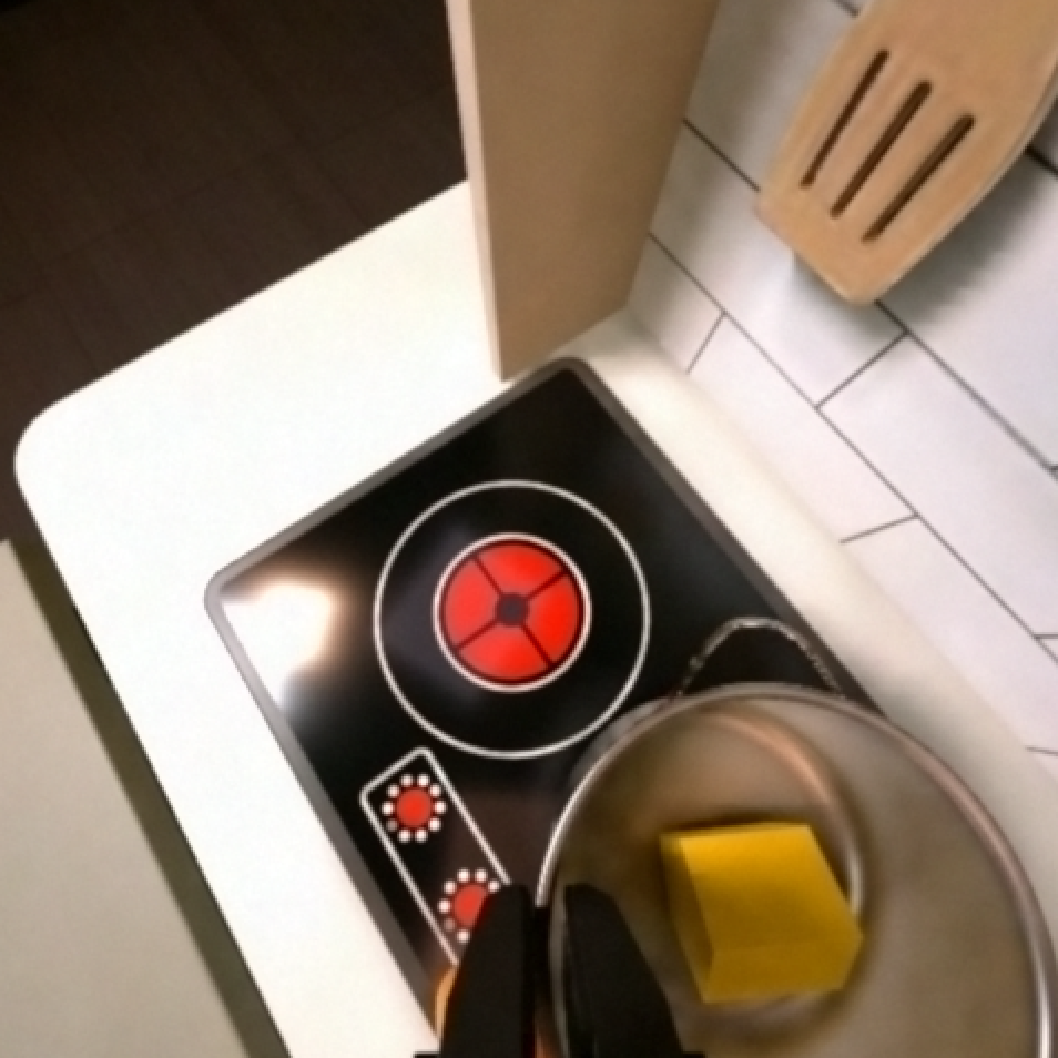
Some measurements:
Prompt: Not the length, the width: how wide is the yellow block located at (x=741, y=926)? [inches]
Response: 2.0 in

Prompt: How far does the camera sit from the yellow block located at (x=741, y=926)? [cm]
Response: 11.2 cm

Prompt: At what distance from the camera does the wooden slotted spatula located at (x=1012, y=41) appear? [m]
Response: 0.065 m

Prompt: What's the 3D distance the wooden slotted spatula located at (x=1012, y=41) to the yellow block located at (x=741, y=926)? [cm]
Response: 18.1 cm

